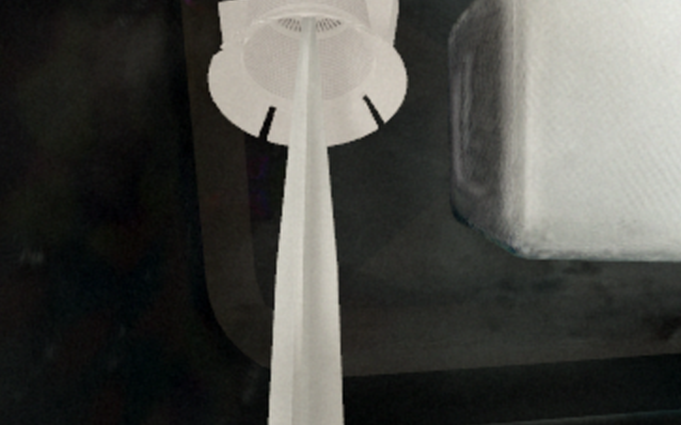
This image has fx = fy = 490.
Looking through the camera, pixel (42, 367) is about 13.9 cm away.
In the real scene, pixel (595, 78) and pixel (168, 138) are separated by 17.1 cm, point to point.
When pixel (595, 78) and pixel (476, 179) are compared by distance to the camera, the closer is pixel (595, 78).
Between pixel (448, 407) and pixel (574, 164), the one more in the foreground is pixel (574, 164).
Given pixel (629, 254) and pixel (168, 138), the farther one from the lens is pixel (168, 138).
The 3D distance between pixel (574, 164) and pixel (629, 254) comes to 4.1 cm.
